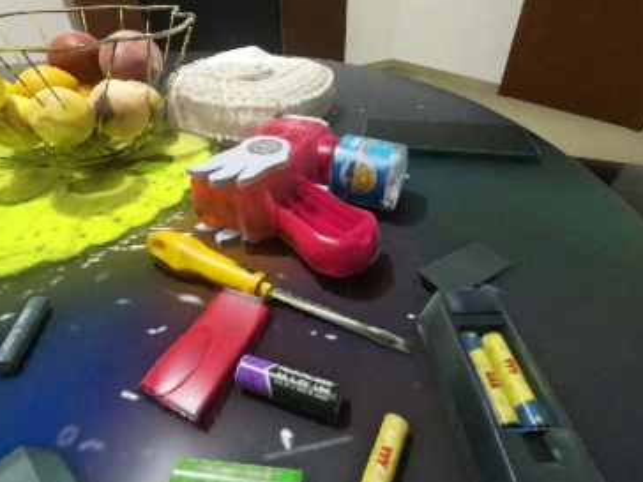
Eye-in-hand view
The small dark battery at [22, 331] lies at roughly 0.194 meters from the camera.
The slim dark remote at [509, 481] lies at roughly 0.136 meters from the camera.
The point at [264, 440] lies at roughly 0.166 meters from the camera.
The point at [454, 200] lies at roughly 0.312 meters from the camera.
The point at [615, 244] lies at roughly 0.269 meters from the camera.
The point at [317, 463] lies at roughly 0.159 meters from the camera.
